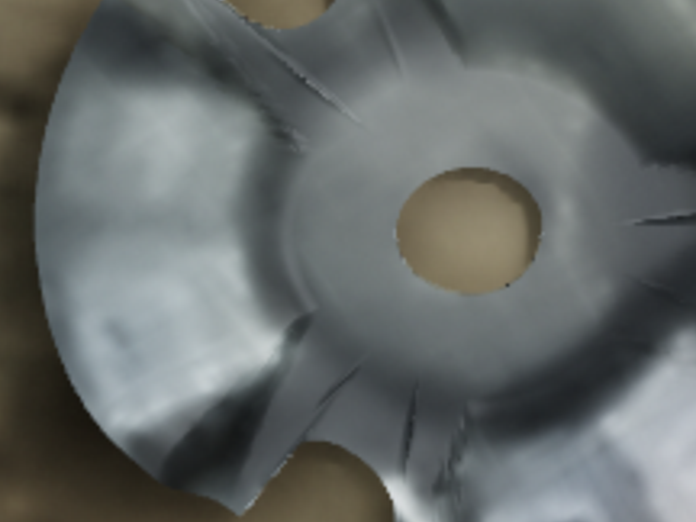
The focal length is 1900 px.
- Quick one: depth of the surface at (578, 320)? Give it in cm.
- 19.8 centimeters
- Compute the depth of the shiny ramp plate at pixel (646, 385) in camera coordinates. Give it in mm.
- 196 millimeters
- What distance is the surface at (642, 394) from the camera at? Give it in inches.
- 7.7 inches
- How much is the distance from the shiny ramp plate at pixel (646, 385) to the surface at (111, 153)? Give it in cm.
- 5.9 centimeters
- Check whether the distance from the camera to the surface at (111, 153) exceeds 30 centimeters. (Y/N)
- N
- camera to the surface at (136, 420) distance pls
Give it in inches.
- 7.6 inches
